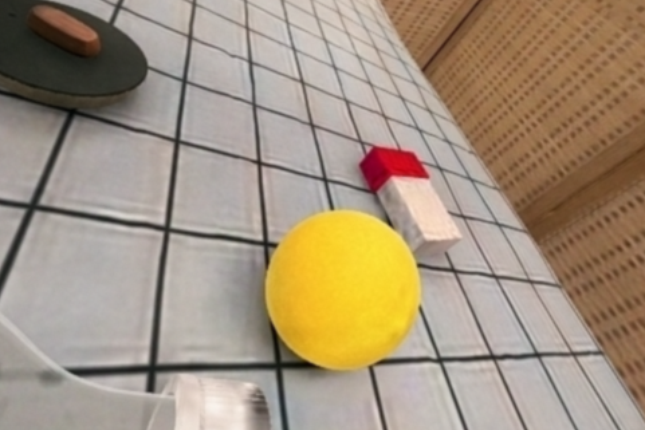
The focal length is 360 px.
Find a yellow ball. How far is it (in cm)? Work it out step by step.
Location: (357, 294)
Endpoints: (343, 210), (343, 369)
Span in pixels = 369 - 210 = 159 px
True span ≈ 4.6 cm
Depth = focal length * true span / span in pixels = 360 * 4.6 / 159 = 10.4 cm
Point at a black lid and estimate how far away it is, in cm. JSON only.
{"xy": [107, 73], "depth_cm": 14.5}
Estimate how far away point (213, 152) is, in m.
0.17
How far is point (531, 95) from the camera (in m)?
0.64
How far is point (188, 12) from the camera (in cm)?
23.8
